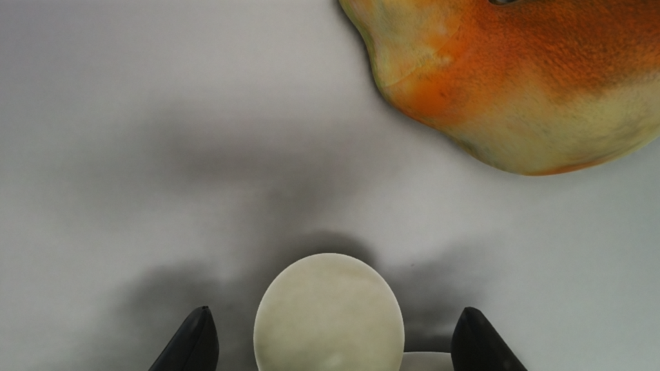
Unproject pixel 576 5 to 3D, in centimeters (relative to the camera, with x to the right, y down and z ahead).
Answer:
(5.0, -3.6, 6.5)

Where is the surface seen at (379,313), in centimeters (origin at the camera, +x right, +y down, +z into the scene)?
(1.3, 3.4, 8.4)

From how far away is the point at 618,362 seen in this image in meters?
0.202

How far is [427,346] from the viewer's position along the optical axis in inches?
6.29

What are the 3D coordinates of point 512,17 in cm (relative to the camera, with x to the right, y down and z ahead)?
(4.0, -3.7, 7.1)

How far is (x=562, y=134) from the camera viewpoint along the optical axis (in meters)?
0.069

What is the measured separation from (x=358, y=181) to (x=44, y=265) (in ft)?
0.340

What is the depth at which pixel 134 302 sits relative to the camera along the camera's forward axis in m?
0.116

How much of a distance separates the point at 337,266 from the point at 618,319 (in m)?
0.181

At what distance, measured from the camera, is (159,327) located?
12.5cm

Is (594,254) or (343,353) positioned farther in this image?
(594,254)

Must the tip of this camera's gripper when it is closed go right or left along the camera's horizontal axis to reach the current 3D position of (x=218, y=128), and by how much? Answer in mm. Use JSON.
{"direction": "left", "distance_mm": 32}

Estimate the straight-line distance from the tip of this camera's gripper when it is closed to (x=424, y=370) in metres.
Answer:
0.054

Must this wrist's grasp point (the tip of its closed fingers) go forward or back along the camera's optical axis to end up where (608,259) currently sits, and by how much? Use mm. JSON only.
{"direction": "forward", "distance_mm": 35}

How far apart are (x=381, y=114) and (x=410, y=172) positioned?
2.3 cm

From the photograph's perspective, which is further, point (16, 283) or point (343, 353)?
point (16, 283)

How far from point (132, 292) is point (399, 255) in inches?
3.85

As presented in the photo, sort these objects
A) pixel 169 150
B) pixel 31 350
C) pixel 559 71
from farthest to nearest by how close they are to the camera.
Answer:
pixel 31 350 > pixel 169 150 > pixel 559 71

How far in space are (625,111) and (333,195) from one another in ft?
0.239

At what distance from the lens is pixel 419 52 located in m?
0.070

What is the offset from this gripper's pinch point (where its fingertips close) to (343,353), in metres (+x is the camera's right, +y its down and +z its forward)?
(0.002, -0.007, -0.031)

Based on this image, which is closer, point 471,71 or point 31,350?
point 471,71

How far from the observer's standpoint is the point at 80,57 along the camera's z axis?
7.3cm

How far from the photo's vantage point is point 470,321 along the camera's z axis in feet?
0.322

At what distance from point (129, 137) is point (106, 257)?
0.149ft

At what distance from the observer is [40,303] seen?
0.360 feet

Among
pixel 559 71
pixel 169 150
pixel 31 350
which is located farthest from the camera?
pixel 31 350
